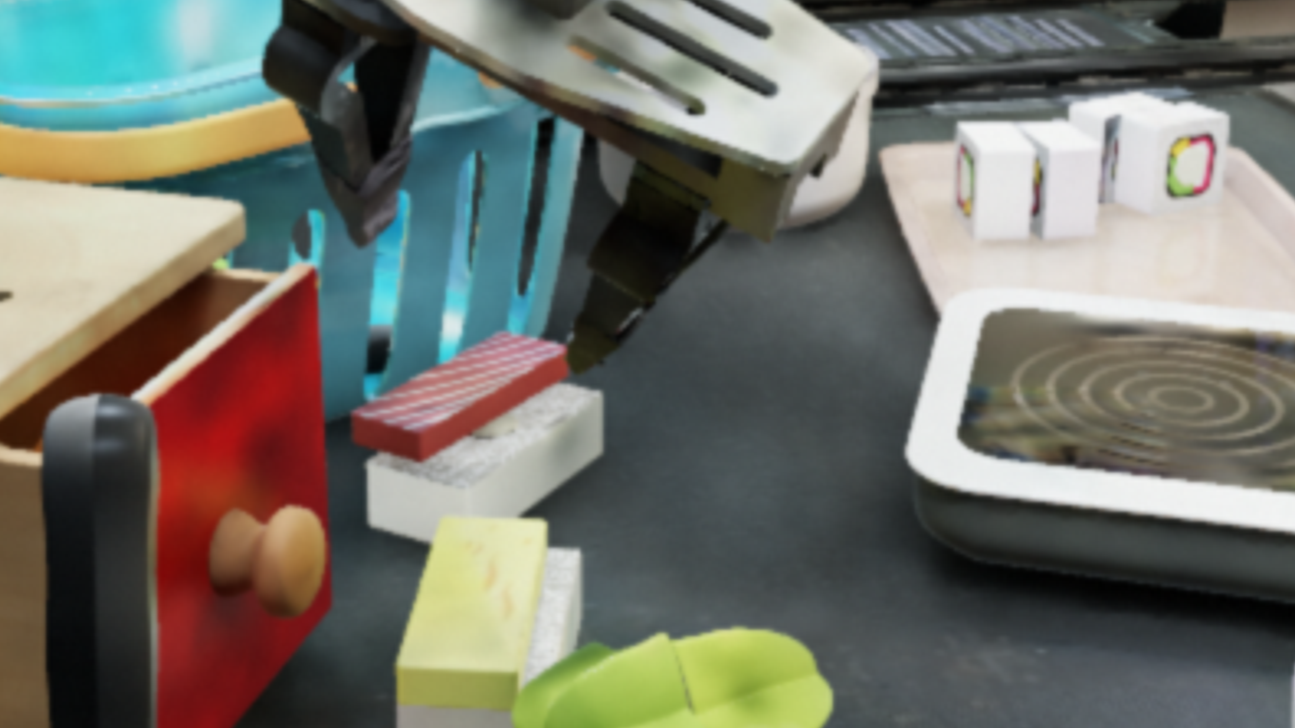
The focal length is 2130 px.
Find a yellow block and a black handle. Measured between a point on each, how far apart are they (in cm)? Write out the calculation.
Yellow block: pixel (447, 650), depth: about 47.9 cm
Black handle: pixel (99, 696), depth: about 25.0 cm
Gap in the image plane: about 5.5 cm
Depth gap = 47.9 - 25.0 = 22.9 cm
Distance = sqrt(gap in the image plane^2 + depth gap^2) = sqrt(5.5^2 + 22.9^2) = 23.6 cm
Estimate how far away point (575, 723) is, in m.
0.443
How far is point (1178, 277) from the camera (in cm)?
78.1
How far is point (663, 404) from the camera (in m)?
0.688
